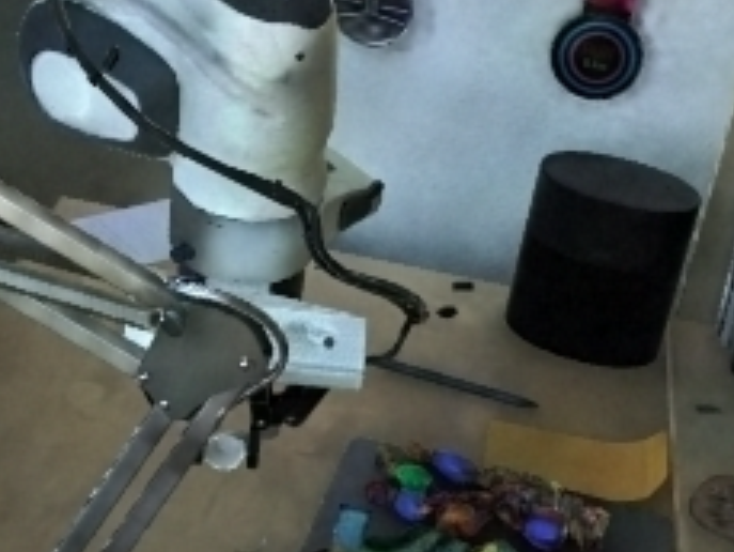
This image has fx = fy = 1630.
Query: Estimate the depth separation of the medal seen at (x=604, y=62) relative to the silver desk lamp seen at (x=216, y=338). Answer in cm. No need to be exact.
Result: About 85 cm.
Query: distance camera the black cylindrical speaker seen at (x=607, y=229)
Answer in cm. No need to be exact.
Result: About 133 cm.
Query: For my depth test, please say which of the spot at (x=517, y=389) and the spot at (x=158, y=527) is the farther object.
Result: The spot at (x=517, y=389).
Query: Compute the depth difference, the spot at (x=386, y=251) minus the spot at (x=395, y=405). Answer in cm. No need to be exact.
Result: About 31 cm.
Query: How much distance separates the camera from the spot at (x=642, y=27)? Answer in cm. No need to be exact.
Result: About 146 cm.
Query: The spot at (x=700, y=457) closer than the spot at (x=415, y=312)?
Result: No.
